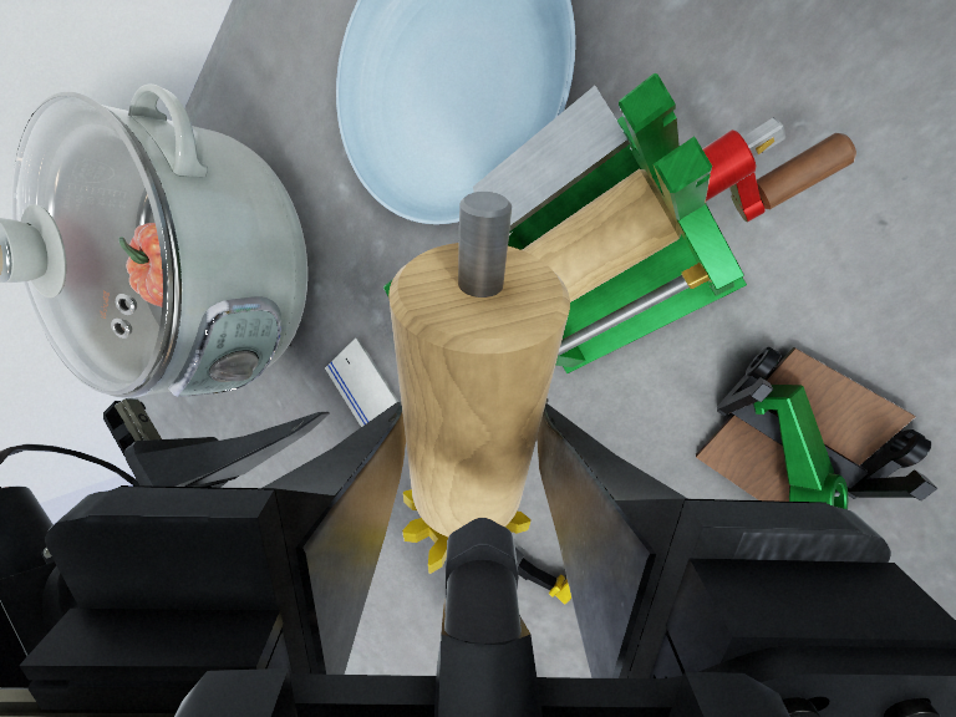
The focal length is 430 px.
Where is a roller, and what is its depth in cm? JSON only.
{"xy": [477, 380], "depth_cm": 8.6}
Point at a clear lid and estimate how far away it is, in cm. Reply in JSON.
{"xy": [87, 296], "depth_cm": 31.8}
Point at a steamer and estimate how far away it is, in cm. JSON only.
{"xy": [250, 250], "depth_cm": 34.9}
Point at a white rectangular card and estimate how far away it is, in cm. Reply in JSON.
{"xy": [369, 393], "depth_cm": 41.8}
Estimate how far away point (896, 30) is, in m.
0.222
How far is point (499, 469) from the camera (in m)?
0.113
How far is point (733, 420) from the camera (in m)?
0.279
